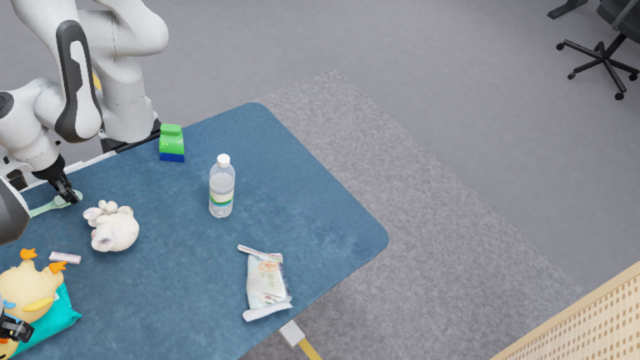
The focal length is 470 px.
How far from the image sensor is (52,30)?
2.906 feet

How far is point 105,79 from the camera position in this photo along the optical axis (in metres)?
1.23

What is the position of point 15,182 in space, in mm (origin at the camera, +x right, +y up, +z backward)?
(-674, -6, -1041)

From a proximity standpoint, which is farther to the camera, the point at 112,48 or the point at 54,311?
the point at 112,48

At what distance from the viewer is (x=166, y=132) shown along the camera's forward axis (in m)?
1.35

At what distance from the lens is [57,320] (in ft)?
3.37

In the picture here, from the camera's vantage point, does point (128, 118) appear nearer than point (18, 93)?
No

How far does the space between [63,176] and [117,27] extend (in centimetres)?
38.1

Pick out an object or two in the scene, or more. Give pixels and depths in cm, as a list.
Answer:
- clear water bottle (224, 187): 119.0 cm
- white printed snack bag (261, 287): 116.9 cm

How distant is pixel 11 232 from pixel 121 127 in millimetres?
728

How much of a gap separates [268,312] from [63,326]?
1.481 feet

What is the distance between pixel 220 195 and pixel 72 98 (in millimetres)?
414

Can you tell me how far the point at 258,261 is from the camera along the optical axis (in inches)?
48.26

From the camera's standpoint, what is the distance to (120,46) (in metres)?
1.15

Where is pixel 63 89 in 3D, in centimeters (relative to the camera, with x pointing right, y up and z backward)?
(-51.4, 18.1, -94.4)

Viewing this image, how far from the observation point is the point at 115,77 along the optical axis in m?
1.22

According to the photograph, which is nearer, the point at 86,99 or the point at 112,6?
the point at 86,99

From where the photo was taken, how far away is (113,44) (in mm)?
1144
